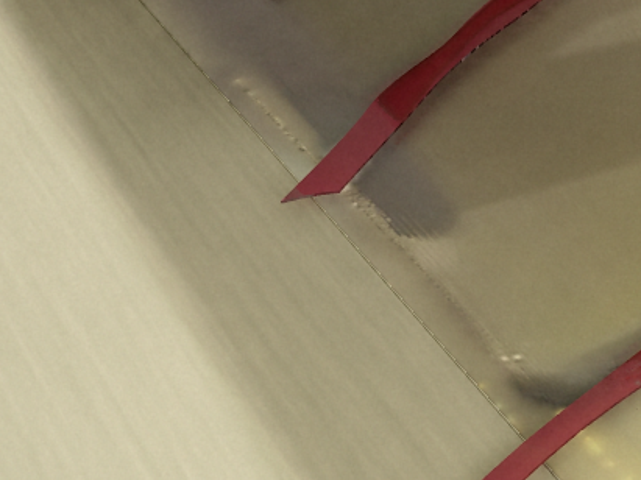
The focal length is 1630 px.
Looking at this photo, would you say the surface at (x=89, y=208) is nearer to the camera than the surface at (x=331, y=430)? -> No
Estimate the camera's range to the surface at (x=49, y=122). Report lengths in inches. Number only. -> 16.7
Give an estimate of the distance between the surface at (x=331, y=430) and the surface at (x=49, y=122). Report lengths in inches. Number only. -> 5.4
Tell me the distance from the camera to the surface at (x=392, y=300). Report lengths in inches. Number only. -> 14.1
please estimate depth for the surface at (x=244, y=63)
Report lengths in inches. Number only. -> 17.0
What depth would a depth sensor at the camera report for the surface at (x=259, y=282) (inches)? Number only. -> 14.5
